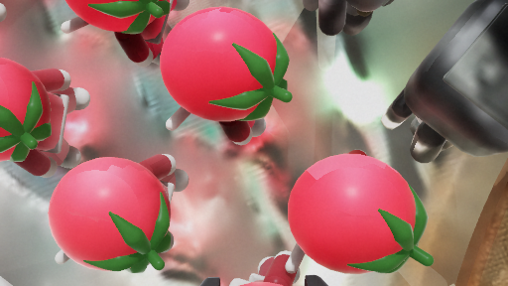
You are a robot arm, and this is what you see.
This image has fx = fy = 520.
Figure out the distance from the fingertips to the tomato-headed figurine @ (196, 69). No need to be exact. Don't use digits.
Two inches.
